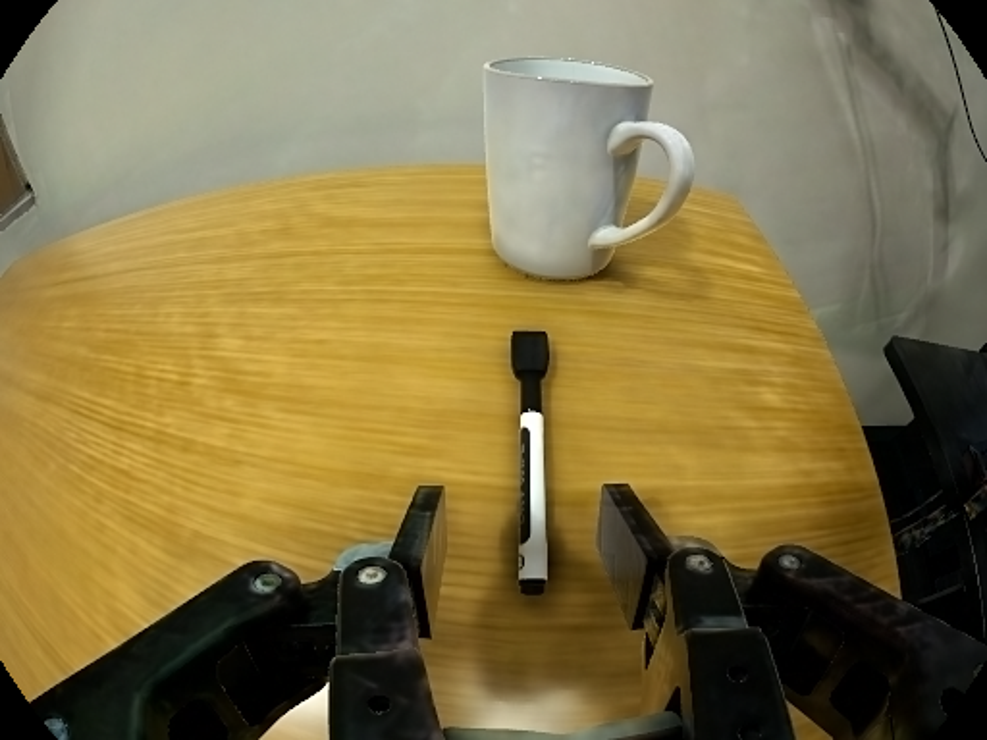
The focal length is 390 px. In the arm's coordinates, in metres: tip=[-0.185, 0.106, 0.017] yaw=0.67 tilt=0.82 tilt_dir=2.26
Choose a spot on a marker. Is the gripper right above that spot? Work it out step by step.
Marker: pixel (536, 478)
Going straight down, the gripper lands at: (516, 543)
Gap right in the image ~ 0.007 m
Gap up in the image ~ 0.022 m
Image right, in the arm's axes = (cos(yaw), sin(yaw)) = (cos(0.67), sin(0.67)) = (0.784, 0.621)
Image up, in the arm's axes = (-sin(yaw), cos(yaw)) = (-0.621, 0.784)
Move = gap right * image right + gap up * image up = 0.007 * (0.784, 0.621) + 0.022 * (-0.621, 0.784) = (-0.008, 0.022) m
Goal = tip + move = (-0.185, 0.106) + (-0.008, 0.022) = (-0.193, 0.128) m
Length of the move = sqrt((-0.008)**2 + 0.022**2) = 0.023 m
Lined up (within 0.02 m)? 0.023 >= 0.02, so no
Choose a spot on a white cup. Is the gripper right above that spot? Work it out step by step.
White cup: pixel (546, 205)
Going straight down, the gripper lands at: (516, 543)
Gap right in the image ~ 0.018 m
Gap up in the image ~ 0.147 m
Image right, in the arm's axes = (cos(yaw), sin(yaw)) = (cos(0.67), sin(0.67)) = (0.784, 0.621)
Image up, in the arm's axes = (-sin(yaw), cos(yaw)) = (-0.621, 0.784)
Move = gap right * image right + gap up * image up = 0.018 * (0.784, 0.621) + 0.147 * (-0.621, 0.784) = (-0.077, 0.126) m
Goal = tip + move = (-0.185, 0.106) + (-0.077, 0.126) = (-0.262, 0.232) m
Length of the move = sqrt((-0.077)**2 + 0.126**2) = 0.148 m
Lined up (within 0.02 m)? 0.148 >= 0.02, so no
